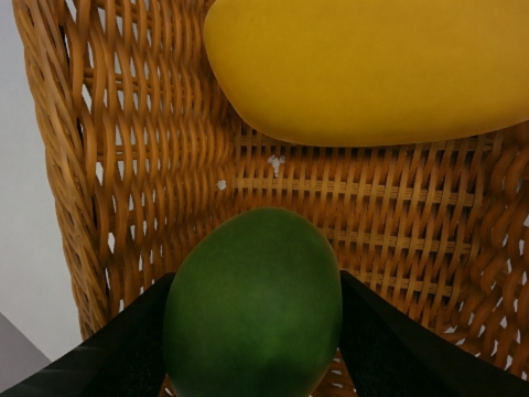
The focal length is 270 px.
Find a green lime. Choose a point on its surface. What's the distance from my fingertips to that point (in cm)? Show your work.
Where the fingertips would meet: pixel (255, 294), depth ≈ 11.2 cm
Green lime: pixel (241, 286), depth ≈ 7.5 cm
Ahead = object depth - fingertip depth = 7.5 - 11.2 = -3.7 cm
Right of the fingertips ≈ -0.4 cm
Down from the fingertips ≈ -1.5 cm
Straight-line distance = √(ahead² + right² + down²) = √((-3.7)² + (-0.4)² + (-1.5)²) = 4.0 cm
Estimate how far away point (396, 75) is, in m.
0.073
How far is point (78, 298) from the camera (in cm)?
9.6
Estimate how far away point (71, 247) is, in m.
0.092
